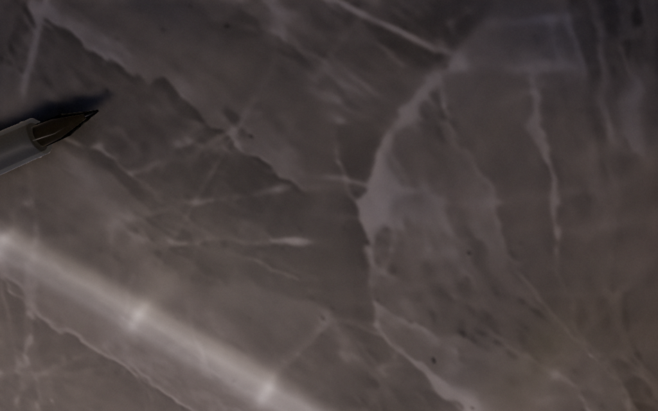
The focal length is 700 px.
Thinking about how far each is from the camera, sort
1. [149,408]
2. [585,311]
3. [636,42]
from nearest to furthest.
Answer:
[636,42] → [585,311] → [149,408]

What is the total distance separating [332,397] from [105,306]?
0.232ft

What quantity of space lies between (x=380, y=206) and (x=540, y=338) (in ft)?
0.191

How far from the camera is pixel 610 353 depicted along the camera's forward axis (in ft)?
0.636

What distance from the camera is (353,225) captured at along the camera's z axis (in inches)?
7.42

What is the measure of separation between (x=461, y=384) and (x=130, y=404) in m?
0.099

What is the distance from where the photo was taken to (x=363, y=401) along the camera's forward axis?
205 millimetres

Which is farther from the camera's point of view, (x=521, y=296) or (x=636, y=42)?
(x=521, y=296)

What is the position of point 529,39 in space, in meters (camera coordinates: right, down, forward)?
(0.048, -0.040, 0.170)

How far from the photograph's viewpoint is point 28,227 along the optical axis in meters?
0.197

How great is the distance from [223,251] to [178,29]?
0.060 metres

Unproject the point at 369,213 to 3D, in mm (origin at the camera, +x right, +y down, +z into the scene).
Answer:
(11, 2, 187)

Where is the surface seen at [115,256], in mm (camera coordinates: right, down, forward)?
(-60, 14, 197)

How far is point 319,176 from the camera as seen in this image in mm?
185

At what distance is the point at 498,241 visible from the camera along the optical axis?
0.187 meters

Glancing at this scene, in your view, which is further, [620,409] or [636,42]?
[620,409]

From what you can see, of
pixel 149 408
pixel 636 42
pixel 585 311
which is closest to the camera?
pixel 636 42

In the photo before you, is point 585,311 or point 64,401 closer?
point 585,311

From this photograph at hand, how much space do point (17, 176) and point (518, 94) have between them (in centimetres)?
13.5

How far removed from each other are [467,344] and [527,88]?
2.85 inches

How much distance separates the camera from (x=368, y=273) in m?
0.193

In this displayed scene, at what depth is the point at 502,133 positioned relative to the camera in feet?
0.583

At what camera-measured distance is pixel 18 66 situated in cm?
18.2
